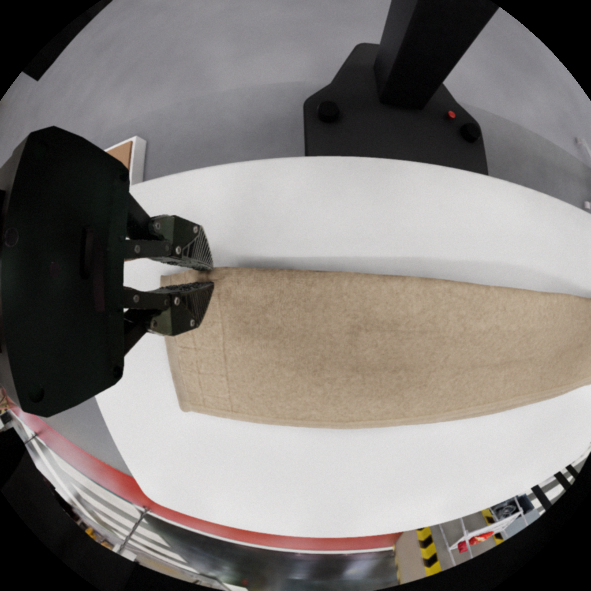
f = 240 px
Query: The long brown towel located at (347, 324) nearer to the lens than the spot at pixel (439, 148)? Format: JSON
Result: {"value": true}
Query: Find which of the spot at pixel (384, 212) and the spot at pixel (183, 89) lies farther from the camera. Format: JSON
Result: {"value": "spot at pixel (183, 89)"}
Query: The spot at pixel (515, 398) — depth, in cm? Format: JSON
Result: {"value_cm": 21.1}
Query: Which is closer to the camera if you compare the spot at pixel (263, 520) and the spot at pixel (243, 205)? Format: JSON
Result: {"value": "spot at pixel (243, 205)"}
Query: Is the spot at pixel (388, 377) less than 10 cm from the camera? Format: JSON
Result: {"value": false}
